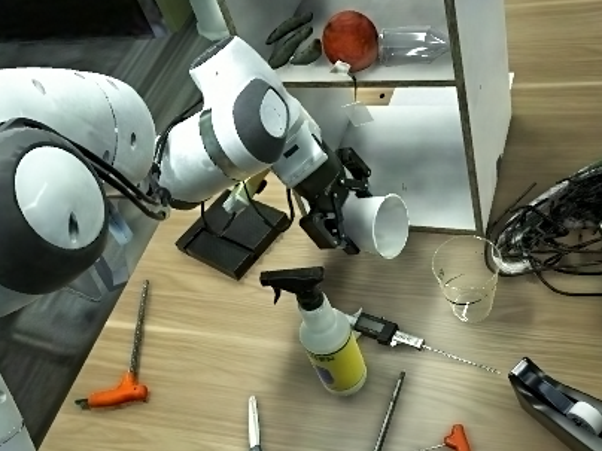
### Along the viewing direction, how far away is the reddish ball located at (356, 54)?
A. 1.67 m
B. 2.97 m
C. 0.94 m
C. 0.94 m

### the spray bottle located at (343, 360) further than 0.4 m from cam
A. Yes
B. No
A. Yes

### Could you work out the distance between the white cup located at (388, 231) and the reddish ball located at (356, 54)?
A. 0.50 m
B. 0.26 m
B. 0.26 m

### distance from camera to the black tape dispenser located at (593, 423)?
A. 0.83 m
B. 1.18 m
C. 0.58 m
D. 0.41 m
A. 0.83 m

